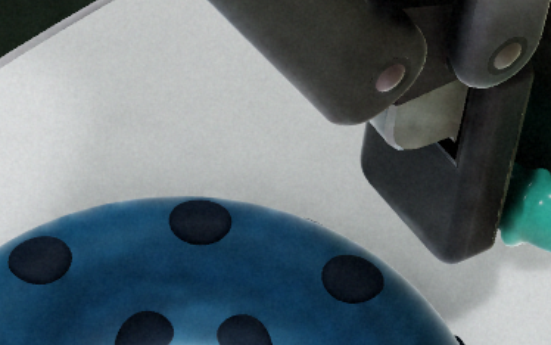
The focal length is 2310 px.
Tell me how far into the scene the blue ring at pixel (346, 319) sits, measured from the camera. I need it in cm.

36.8

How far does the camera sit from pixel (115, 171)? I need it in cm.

42.3

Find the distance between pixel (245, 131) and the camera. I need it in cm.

43.1

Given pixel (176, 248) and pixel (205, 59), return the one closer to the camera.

pixel (176, 248)

